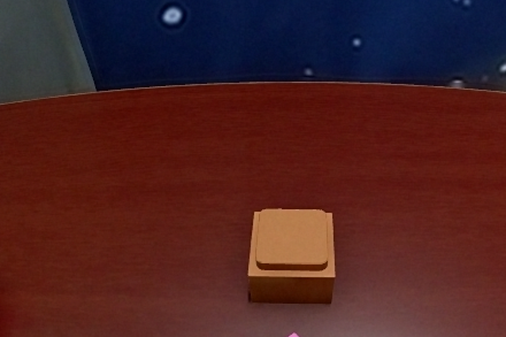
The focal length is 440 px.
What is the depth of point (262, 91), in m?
0.273
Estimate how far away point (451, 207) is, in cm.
20.9
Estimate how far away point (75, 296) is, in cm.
16.9
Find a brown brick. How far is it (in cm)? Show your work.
Position in the image: (305, 246)
Edges: (292, 209), (292, 303)
Size in pixels = 303 − 209 = 94 px
True size ≈ 3.7 cm
Distance from the camera = focal length × true size ÷ size in pixels = 440 × 3.7 ÷ 94 = 17.3 cm
